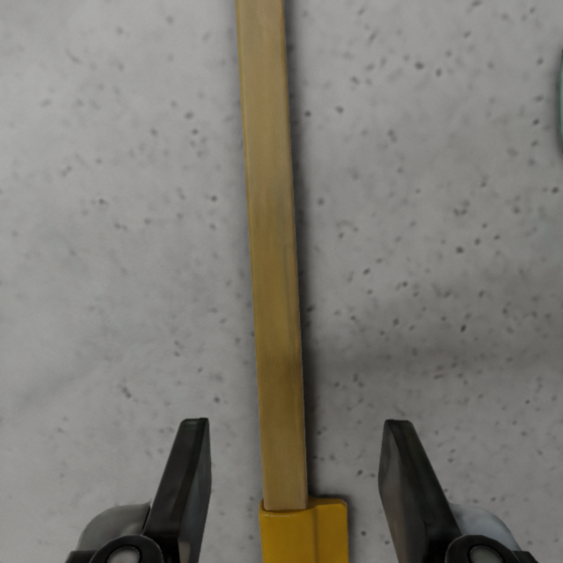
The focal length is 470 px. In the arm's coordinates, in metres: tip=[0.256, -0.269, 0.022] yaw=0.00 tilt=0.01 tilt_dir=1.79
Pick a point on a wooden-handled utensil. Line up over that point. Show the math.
Wooden-handled utensil: pixel (288, 504)
Spot straight below the gripper: (292, 365)
Gap right in the image ≈ -0.002 m
Gap up in the image ≈ -0.059 m
Image right, in the arm's axes = (cos(yaw), sin(yaw)) = (cos(0.00), sin(0.00)) = (1.000, 0.000)
Image up, in the arm's axes = (-sin(yaw), cos(yaw)) = (0.000, 1.000)
Move = gap right × image right + gap up × image up = -0.002 × (1.000, 0.000) + (-0.059) × (0.000, 1.000) = (-0.002, -0.059) m
Goal = tip + move = (0.256, -0.269) + (-0.002, -0.059) = (0.254, -0.328) m
Distance to move = √((-0.002)² + (-0.059)²) = 0.059 m
Lined up to begin with (within 0.02 m)? 0.059 ≥ 0.02, so no
